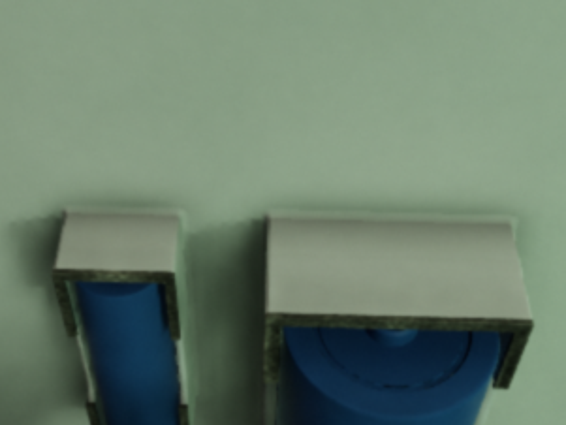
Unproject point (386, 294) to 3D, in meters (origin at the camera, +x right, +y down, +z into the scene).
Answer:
(0.015, 0.012, 0.134)

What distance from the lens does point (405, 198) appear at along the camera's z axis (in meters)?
0.141

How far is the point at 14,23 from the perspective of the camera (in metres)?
0.118

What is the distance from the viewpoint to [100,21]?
0.118m

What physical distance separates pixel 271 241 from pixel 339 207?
0.012m

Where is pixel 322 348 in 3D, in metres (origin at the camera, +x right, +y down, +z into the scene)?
(0.006, 0.020, 0.134)

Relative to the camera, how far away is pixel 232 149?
0.440 ft

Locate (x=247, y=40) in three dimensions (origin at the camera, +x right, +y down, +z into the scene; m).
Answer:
(-0.005, -0.022, 0.120)

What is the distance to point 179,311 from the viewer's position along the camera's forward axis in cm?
14.5

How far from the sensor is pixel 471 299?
13.4 centimetres

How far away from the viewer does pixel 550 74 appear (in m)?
0.124

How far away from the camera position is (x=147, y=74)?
12.4 centimetres

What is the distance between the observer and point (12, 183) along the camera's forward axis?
0.140m

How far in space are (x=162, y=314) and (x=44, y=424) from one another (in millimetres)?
64
